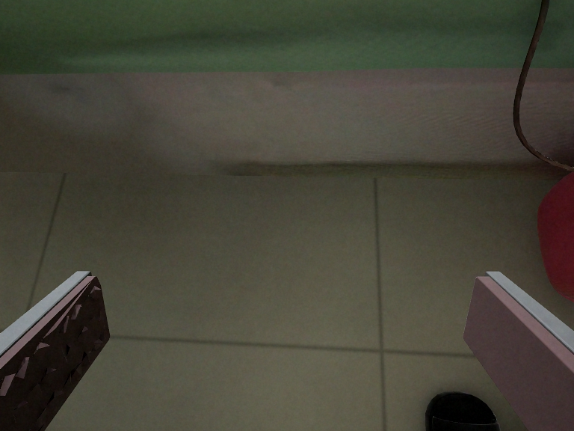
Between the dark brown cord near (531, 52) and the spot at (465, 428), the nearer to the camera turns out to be the dark brown cord near (531, 52).
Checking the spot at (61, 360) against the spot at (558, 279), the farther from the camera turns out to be the spot at (558, 279).
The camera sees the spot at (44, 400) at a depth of 6.7 centimetres.
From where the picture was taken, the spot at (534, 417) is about 6.6 centimetres away.
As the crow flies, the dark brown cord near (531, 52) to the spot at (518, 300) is 24.9 centimetres.
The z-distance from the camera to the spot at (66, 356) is 7.4 centimetres.
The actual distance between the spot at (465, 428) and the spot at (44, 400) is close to 52.6 centimetres.
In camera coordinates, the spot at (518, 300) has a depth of 7.5 centimetres.
